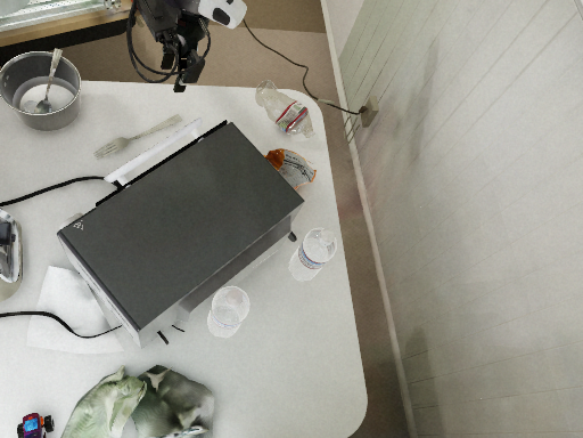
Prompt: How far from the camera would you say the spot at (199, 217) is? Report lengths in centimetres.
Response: It's roughly 82.9cm from the lens.

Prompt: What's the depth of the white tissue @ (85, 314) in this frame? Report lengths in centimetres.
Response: 92.4cm.

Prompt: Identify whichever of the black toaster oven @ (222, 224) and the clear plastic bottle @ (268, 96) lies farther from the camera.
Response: The farther one is the clear plastic bottle.

